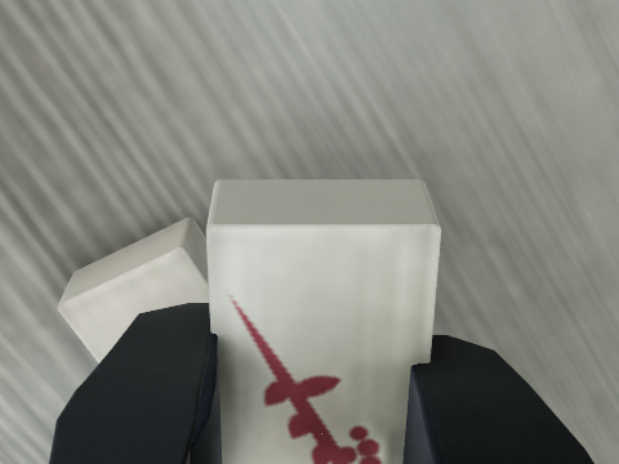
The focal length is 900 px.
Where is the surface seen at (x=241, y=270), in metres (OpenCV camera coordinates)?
(-0.008, 0.005, 0.112)

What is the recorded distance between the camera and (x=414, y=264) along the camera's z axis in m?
0.11

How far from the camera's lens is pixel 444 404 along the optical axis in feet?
0.36

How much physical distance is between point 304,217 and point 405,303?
0.056 feet

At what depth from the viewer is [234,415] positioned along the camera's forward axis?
0.12 metres

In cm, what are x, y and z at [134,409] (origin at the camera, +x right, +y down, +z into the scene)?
(-1.9, 1.9, 9.5)

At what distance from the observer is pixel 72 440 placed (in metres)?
0.09

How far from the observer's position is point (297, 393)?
121mm

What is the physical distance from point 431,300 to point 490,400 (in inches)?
0.56

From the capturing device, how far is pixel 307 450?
125mm

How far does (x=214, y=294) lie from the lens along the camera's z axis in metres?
0.11

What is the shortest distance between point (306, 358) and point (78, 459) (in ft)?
0.13

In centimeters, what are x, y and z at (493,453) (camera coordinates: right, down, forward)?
(2.0, 2.4, 10.0)

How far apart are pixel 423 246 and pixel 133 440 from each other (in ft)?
0.14

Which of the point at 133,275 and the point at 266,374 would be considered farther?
the point at 133,275

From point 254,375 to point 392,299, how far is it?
0.84 inches

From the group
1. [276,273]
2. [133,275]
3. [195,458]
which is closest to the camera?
[195,458]

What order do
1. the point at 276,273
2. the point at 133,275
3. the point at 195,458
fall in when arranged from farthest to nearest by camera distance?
the point at 133,275, the point at 276,273, the point at 195,458

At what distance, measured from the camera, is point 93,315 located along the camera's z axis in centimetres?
17.5

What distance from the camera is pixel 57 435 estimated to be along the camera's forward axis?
9.1cm

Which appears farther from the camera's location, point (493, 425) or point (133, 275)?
point (133, 275)

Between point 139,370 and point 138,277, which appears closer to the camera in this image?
point 139,370
